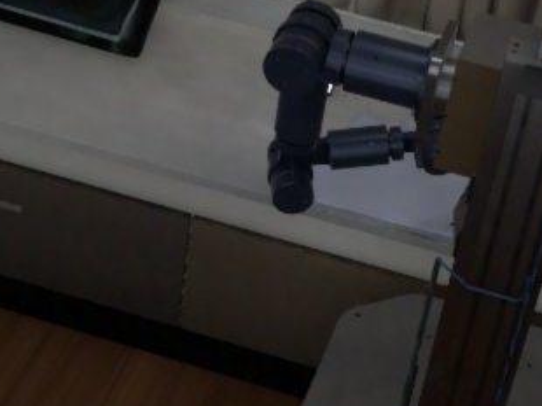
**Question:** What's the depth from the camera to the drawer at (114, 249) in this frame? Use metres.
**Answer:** 3.20 m

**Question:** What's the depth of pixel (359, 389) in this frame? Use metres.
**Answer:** 2.72 m

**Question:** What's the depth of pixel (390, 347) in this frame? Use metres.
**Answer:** 2.82 m

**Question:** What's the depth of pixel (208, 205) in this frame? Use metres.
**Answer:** 3.09 m

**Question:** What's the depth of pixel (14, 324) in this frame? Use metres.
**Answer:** 3.36 m

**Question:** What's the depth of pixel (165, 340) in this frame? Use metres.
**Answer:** 3.30 m

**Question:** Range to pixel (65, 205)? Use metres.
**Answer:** 3.17 m

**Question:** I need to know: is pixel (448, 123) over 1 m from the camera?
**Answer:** Yes

